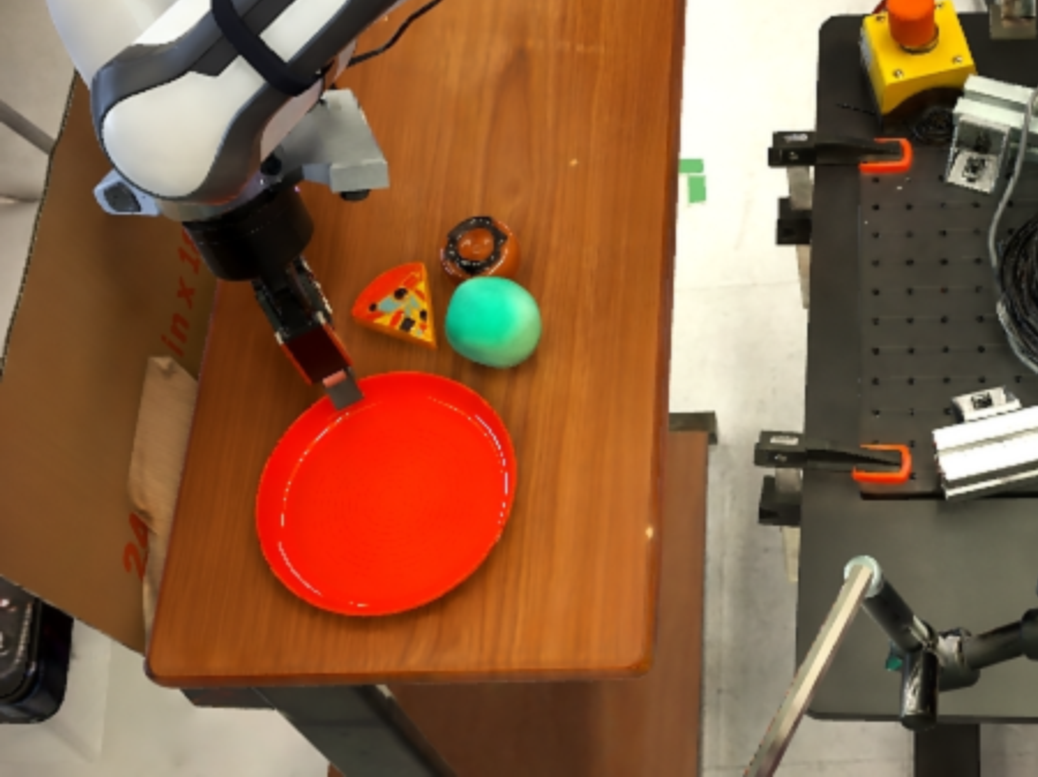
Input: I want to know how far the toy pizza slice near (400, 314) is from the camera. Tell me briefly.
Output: Maybe 1.29 m.
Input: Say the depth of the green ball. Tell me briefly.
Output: 1.24 m.
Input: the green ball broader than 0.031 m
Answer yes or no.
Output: Yes
